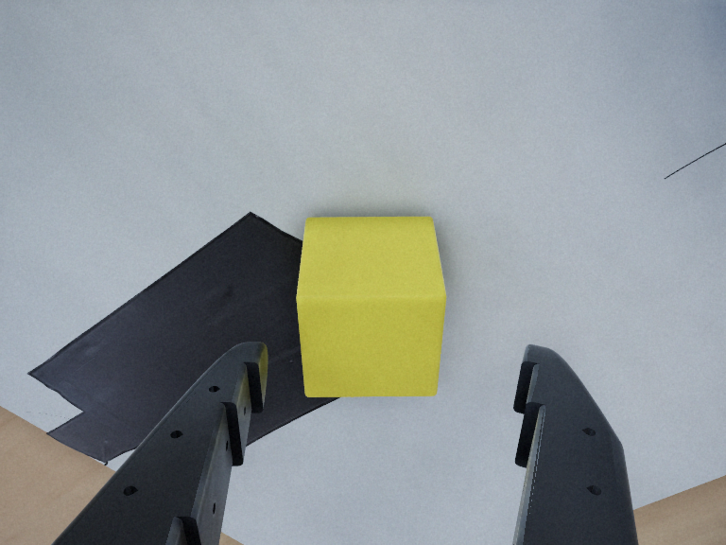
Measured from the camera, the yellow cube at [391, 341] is 11cm away.
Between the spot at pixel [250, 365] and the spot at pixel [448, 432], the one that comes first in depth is the spot at pixel [250, 365].
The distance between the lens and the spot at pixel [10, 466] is 18cm.
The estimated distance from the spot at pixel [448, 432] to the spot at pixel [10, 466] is 13cm.
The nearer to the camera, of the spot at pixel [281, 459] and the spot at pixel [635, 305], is the spot at pixel [635, 305].
